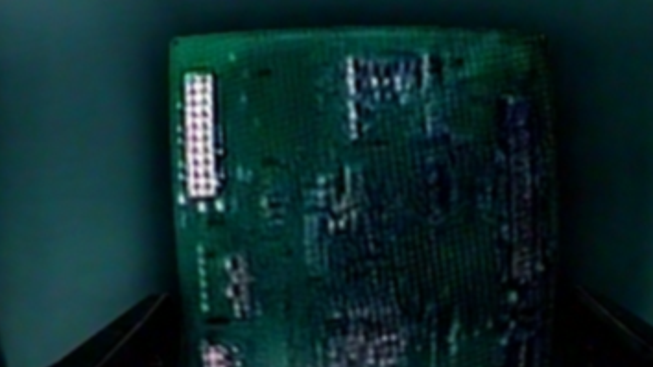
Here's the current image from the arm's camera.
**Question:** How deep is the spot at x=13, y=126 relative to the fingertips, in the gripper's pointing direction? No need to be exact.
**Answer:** Roughly 3 cm ahead of the tips.

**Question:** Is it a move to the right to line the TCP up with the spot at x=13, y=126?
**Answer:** no

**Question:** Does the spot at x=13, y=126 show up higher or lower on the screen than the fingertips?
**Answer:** The spot at x=13, y=126 is higher in the picture.

